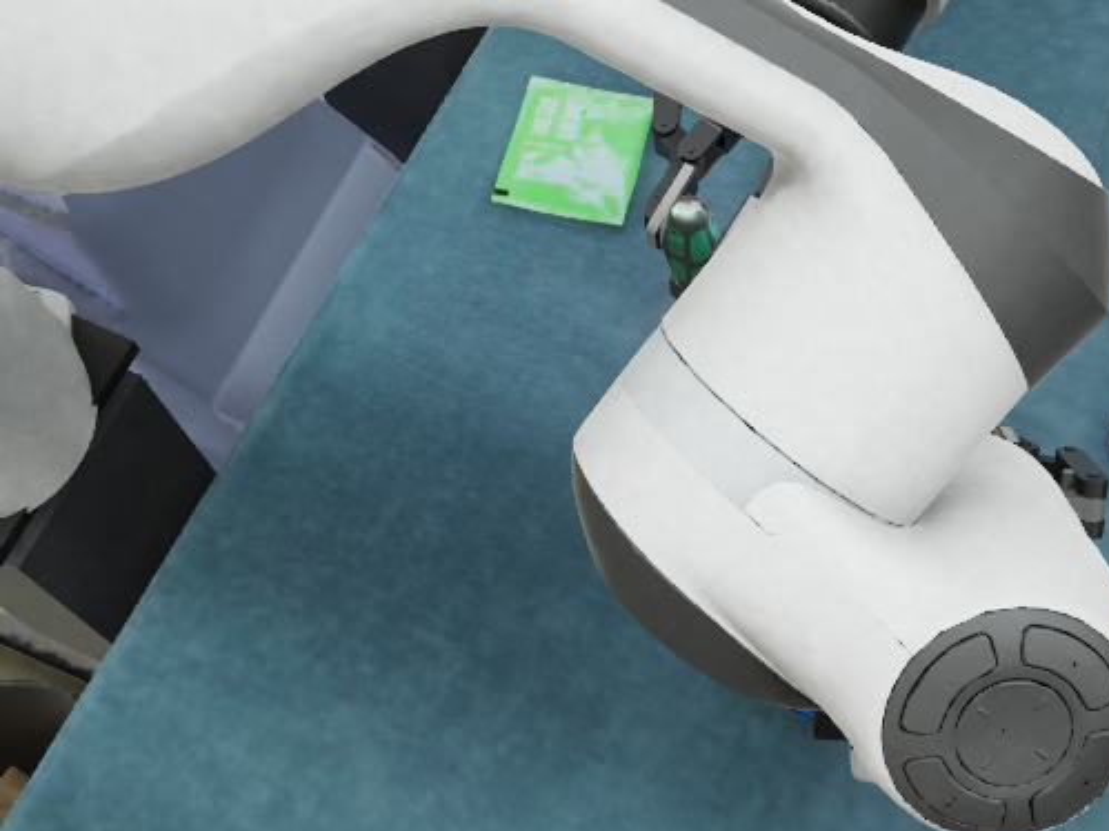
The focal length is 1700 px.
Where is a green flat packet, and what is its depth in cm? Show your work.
Location: (583, 143)
Endpoints: (511, 135), (639, 165)
Span in the image = sqrt((639 - 511)^2 + (165 - 135)^2) = 131 px
True span ≈ 8.9 cm
Distance from the camera = focal length * true span / span in the image = 1700 * 8.9 / 131 = 115.5 cm
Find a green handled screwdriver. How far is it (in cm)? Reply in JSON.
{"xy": [687, 245], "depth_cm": 76.7}
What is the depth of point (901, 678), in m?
0.442
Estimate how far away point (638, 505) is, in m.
0.474
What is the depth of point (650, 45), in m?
0.431
